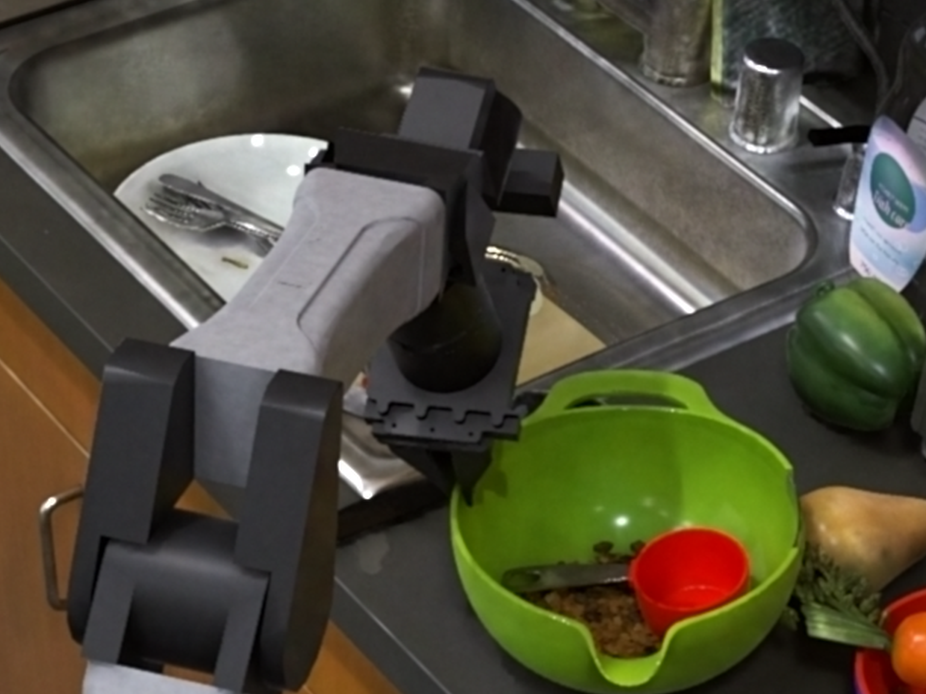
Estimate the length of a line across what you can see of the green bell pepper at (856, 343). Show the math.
True size ≈ 8.8 cm
Edges: (837, 423), (873, 278)
Size in the image = √((873 - 837)² + (423 - 278)²) = 149 px
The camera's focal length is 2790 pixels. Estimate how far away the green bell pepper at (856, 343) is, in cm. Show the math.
Depth = focal length · true size / size in the image = 2790 · 8.8 / 149 = 164.8 cm
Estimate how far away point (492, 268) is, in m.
1.437
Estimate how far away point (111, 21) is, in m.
1.961
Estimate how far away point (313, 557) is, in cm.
108.8
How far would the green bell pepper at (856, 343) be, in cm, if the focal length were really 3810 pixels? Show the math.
Depth = focal length · true size / size in the image = 3810 · 8.8 / 149 = 225.0 cm
